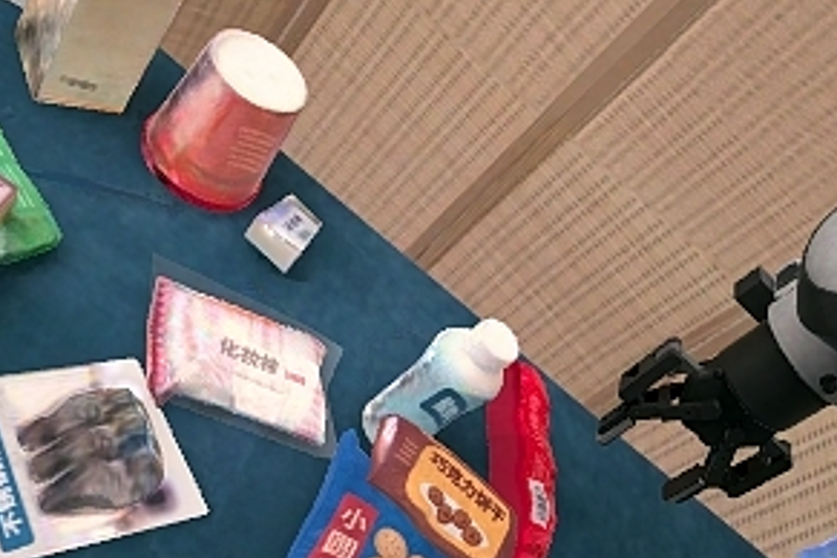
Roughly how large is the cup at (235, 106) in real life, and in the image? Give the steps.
Actual span ≈ 14.9 cm
Endpoints: (181, 188), (276, 46)
Span in the image = √((276 − 181)² + (188 − 46)²) = 171 px
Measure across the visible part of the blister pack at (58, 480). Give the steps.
Actual span ≈ 12.7 cm
Endpoints: (31, 371), (75, 546)
Span in the image = √((75 − 31)² + (546 − 371)²) = 180 px
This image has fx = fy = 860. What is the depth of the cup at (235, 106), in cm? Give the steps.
Distance from the camera = focal length × actual span ÷ span in the image = 860 × 14.9 ÷ 171 = 74.9 cm
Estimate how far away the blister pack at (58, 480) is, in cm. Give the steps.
Distance from the camera = focal length × actual span ÷ span in the image = 860 × 12.7 ÷ 180 = 60.7 cm
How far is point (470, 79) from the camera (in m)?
1.622
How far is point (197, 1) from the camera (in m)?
1.606
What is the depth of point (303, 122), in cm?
182.6
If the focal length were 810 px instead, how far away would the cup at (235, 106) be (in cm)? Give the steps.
Distance from the camera = focal length × actual span ÷ span in the image = 810 × 14.9 ÷ 171 = 70.6 cm
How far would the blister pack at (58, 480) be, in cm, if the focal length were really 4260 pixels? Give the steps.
Distance from the camera = focal length × actual span ÷ span in the image = 4260 × 12.7 ÷ 180 = 300.6 cm
